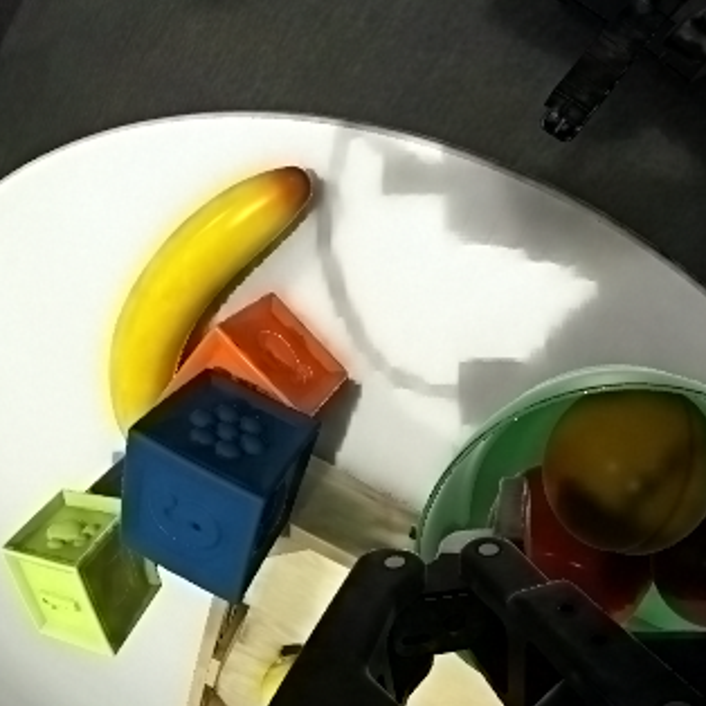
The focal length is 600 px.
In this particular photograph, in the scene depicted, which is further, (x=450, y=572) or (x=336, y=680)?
(x=450, y=572)

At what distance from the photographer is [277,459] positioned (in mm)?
206

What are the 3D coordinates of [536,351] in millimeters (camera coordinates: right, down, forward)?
(79, -1, 253)

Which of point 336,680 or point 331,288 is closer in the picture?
point 336,680

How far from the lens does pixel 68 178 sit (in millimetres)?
297

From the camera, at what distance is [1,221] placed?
32.1 centimetres

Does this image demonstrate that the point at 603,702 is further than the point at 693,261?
No

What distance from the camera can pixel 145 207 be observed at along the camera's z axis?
0.289 metres

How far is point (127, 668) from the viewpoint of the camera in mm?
441

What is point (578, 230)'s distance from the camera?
0.231m

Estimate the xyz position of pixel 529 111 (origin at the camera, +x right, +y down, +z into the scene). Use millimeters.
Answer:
(249, -389, 873)

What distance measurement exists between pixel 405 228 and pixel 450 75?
759 millimetres

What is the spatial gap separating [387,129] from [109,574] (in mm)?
229

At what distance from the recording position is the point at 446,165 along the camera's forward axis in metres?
0.240

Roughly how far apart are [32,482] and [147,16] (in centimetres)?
97.5

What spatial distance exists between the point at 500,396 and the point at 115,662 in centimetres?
40.2

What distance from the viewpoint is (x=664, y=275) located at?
0.737ft
